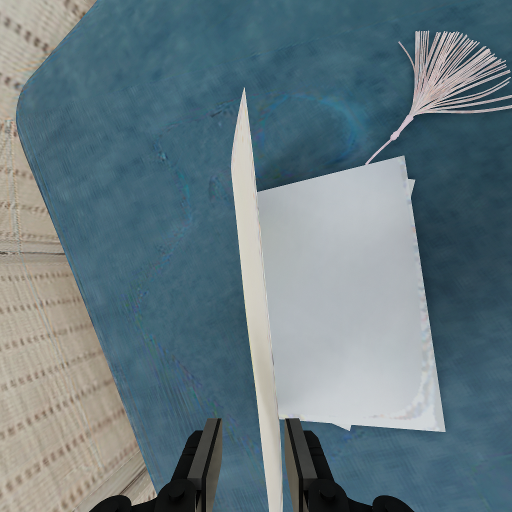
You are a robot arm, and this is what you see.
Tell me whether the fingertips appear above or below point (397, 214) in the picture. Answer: Below.
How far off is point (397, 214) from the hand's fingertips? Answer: 18.6 centimetres.
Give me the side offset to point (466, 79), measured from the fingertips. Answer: 15.8 centimetres to the right.
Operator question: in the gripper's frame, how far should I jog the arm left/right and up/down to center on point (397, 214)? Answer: 11.3 centimetres to the right; 12.3 centimetres up.
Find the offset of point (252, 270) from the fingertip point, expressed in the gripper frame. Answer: 0.1 centimetres to the left; 8.1 centimetres up; 1.1 centimetres forward.
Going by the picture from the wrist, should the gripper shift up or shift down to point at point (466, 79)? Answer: Up.
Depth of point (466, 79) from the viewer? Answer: 19.2 centimetres.
